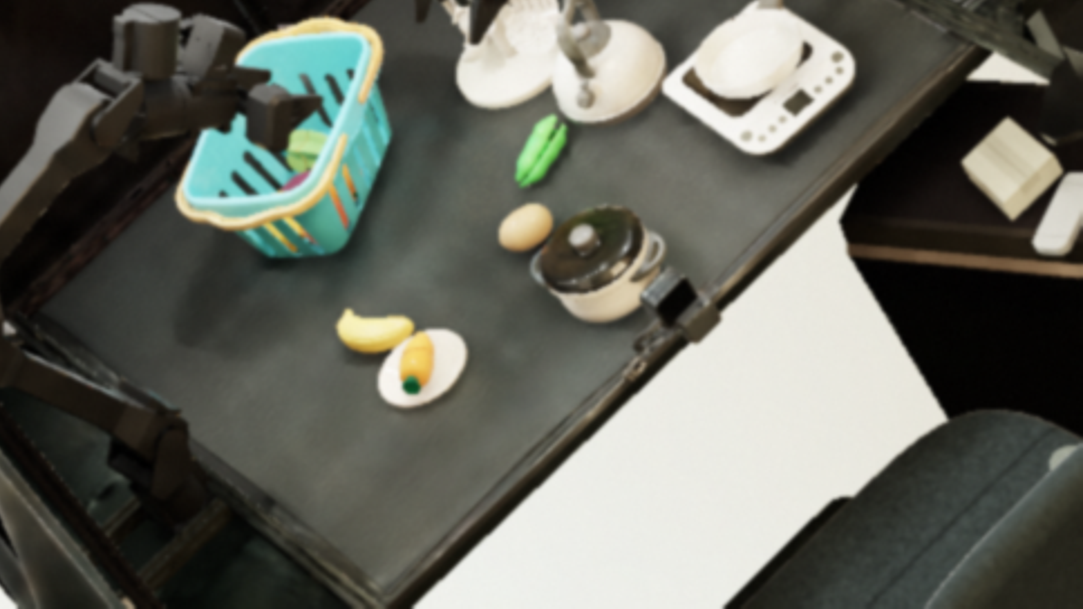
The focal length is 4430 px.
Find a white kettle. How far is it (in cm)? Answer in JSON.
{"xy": [638, 70], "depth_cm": 464.6}
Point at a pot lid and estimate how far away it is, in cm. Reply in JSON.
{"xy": [580, 265], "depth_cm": 443.7}
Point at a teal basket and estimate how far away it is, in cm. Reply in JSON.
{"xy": [347, 142], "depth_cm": 468.5}
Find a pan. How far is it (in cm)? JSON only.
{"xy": [768, 57], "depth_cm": 456.1}
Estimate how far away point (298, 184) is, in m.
4.800
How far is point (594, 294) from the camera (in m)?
4.422
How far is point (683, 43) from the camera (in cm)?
470.1
